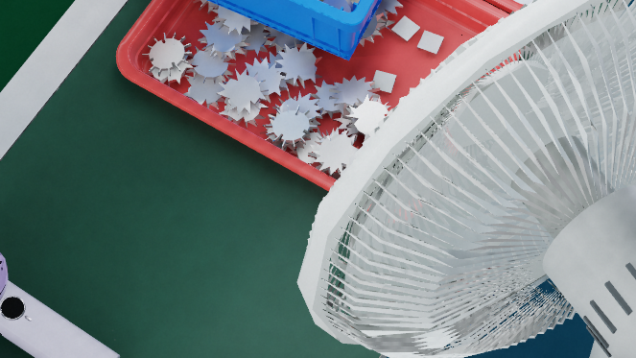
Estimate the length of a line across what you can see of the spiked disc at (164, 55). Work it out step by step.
True size ≈ 4.0 cm
Edges: (150, 62), (190, 44)
Apparent size = √((190 - 150)² + (62 - 44)²) = 44 px
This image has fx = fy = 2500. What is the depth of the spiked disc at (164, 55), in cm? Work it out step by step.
Depth = focal length × true size / apparent size = 2500 × 4.0 / 44 = 227.3 cm
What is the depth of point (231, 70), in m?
2.32
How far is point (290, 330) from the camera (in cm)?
219.3
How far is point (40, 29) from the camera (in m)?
2.34
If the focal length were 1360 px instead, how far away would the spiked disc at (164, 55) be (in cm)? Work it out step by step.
Depth = focal length × true size / apparent size = 1360 × 4.0 / 44 = 123.6 cm
